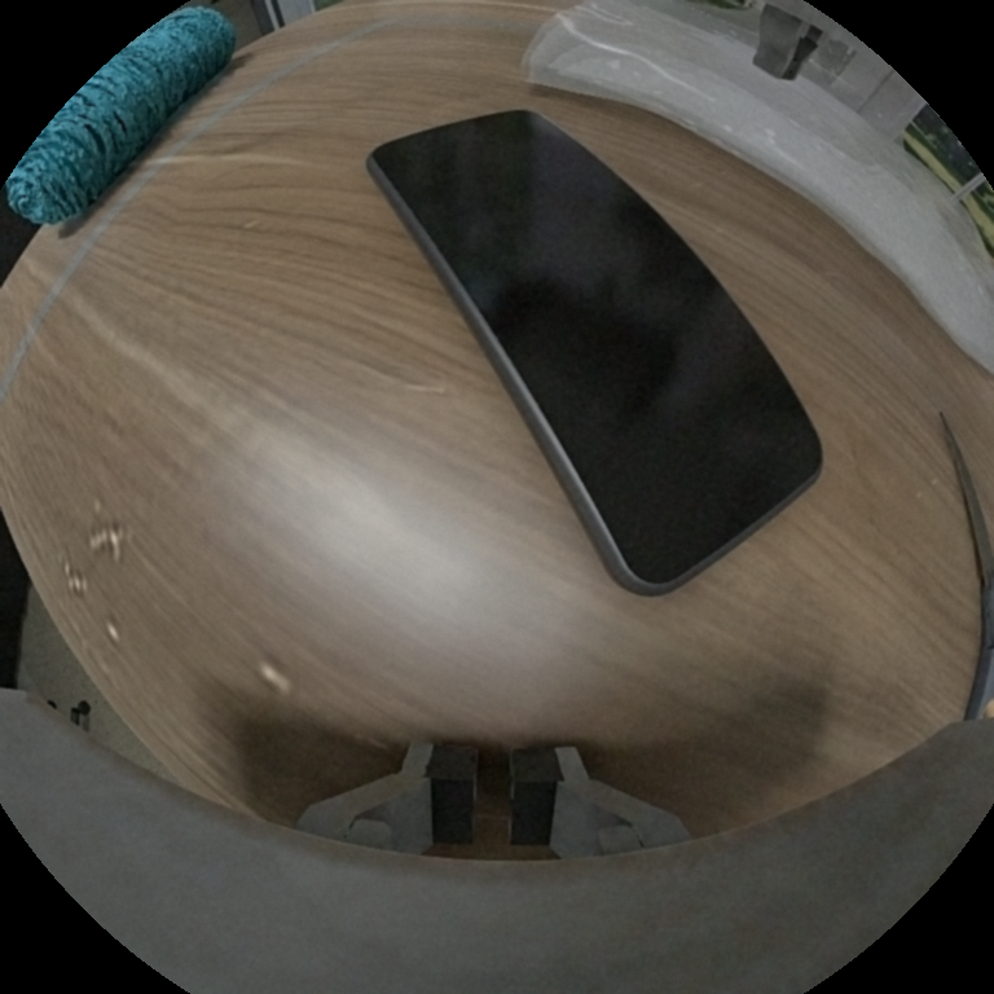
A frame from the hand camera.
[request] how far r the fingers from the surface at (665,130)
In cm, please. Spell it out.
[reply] Twenty-six centimetres
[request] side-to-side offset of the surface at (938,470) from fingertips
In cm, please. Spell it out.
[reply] Nineteen centimetres right
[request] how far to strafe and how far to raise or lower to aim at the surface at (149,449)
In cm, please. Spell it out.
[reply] Eleven centimetres left / eight centimetres up
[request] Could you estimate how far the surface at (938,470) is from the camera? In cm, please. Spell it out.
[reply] Ten centimetres
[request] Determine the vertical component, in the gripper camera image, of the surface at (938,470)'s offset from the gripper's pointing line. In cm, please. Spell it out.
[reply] Eight centimetres up
